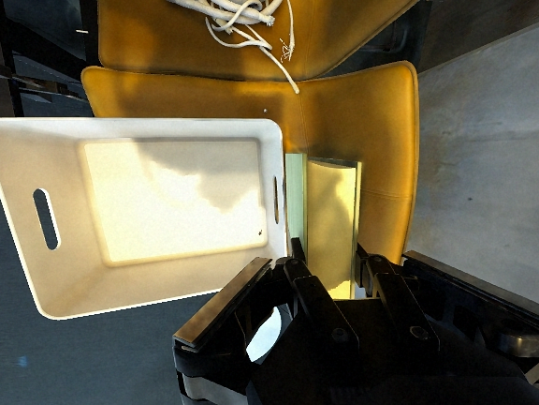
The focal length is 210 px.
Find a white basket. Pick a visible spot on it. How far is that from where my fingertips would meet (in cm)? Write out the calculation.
Where the fingertips would meet: at (322, 247), depth ≈ 16.9 cm
White basket: at (132, 248), depth ≈ 46.8 cm
Ahead = object depth - fingertip depth = 46.8 - 16.9 = 29.9 cm
Right of the fingertips ≈ -37.4 cm
Down from the fingertips ≈ 6.7 cm
Distance = √(ahead² + right² + down²) = √(29.9² + (-37.4)² + 6.7²) = 48.3 cm
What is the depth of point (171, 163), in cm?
45.8
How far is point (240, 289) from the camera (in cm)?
9.2
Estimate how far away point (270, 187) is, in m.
0.448
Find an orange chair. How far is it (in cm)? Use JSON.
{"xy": [185, 41], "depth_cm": 41.0}
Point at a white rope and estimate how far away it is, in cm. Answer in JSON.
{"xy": [225, 14], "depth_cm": 40.4}
